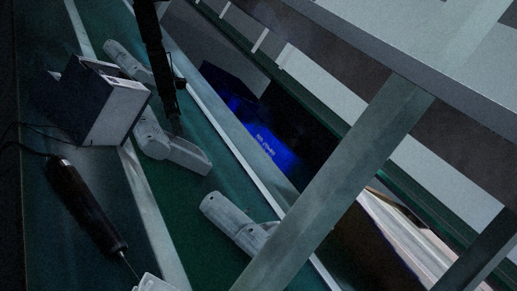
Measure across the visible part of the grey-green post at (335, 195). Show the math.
Physical span ~ 5.5 cm
Endpoints: (313, 178), (349, 207)
Span in the image = sqrt((349 - 313)**2 + (207 - 178)**2) = 46 px
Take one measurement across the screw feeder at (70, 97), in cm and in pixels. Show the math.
Physical span ~ 22.6 cm
Endpoints: (32, 88), (141, 114)
Span in the image = sqrt((141 - 32)**2 + (114 - 88)**2) = 112 px
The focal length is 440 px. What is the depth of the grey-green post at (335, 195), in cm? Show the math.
Distance = focal length * physical span / span in the image = 440 * 5.5 / 46 = 52.6 cm
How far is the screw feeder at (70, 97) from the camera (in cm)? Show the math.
Distance = focal length * physical span / span in the image = 440 * 22.6 / 112 = 88.8 cm
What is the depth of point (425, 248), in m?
1.349
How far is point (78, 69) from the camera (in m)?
0.874
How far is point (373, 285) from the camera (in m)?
1.198
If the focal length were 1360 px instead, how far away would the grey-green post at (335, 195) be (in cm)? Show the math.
Distance = focal length * physical span / span in the image = 1360 * 5.5 / 46 = 162.6 cm
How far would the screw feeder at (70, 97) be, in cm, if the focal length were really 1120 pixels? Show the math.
Distance = focal length * physical span / span in the image = 1120 * 22.6 / 112 = 226.0 cm
